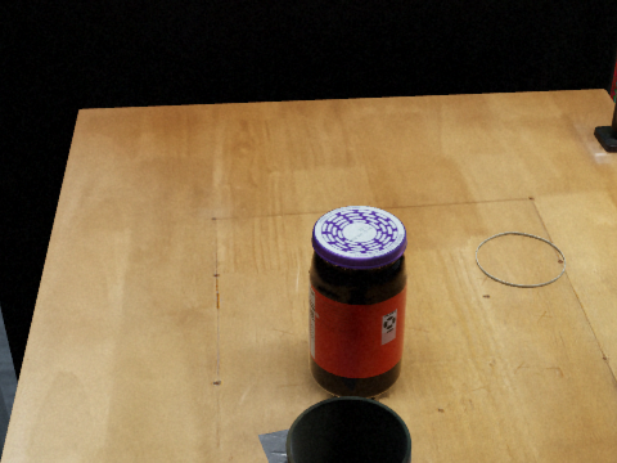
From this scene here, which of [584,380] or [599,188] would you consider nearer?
[584,380]

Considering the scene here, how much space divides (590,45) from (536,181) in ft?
1.295

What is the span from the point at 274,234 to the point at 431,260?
14.6 centimetres

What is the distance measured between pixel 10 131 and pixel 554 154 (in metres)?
0.590

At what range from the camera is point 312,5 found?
1182mm

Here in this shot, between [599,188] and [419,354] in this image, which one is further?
[599,188]

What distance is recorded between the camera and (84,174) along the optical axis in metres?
1.031

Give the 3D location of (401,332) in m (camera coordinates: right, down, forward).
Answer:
(0.068, 0.073, 0.747)

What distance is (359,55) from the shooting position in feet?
4.035

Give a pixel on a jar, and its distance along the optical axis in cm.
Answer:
(342, 346), 73.1 cm

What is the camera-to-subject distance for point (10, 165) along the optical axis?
1159 mm

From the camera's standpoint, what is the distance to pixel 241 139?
1.086 m

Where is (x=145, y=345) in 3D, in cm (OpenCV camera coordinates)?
(-12.9, 9.0, 81.9)

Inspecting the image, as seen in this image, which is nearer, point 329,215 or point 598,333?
point 329,215

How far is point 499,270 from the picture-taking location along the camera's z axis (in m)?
0.895

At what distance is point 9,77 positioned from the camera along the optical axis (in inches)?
44.14

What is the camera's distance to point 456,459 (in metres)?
0.716

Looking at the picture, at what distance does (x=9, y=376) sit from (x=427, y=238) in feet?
4.410
